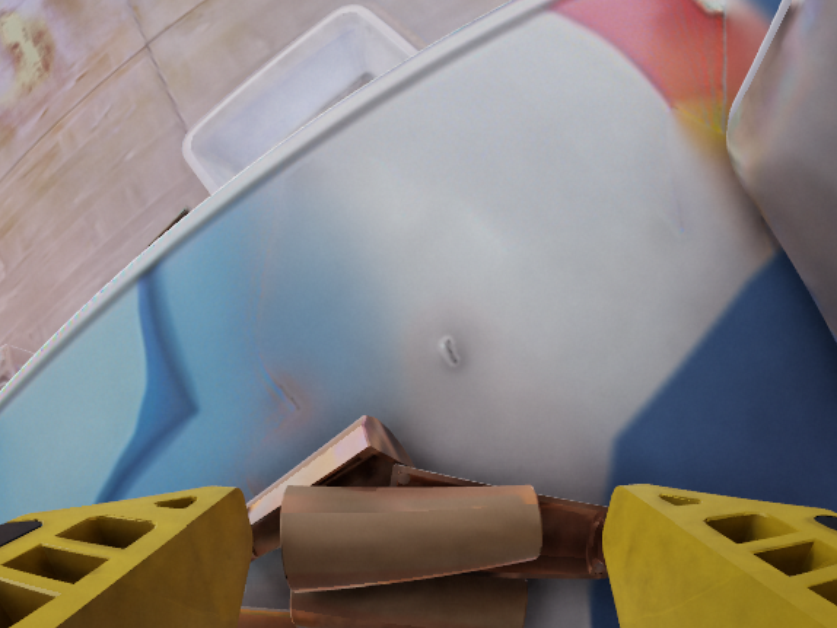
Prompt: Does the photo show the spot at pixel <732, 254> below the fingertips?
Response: No.

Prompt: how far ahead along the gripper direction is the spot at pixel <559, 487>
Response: Roughly 2.0cm ahead of the tips.

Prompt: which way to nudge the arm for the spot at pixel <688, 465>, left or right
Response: My answer: right.

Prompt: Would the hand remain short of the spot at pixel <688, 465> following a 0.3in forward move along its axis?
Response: yes

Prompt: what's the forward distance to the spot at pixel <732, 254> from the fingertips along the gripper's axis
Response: Something like 3.9cm.

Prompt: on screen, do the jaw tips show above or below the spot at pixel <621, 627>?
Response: The jaw tips appear above the spot at pixel <621, 627> in the picture.

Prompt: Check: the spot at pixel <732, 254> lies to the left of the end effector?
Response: no

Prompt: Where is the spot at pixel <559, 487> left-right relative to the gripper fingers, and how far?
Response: For the spot at pixel <559, 487>: 2.9cm right.

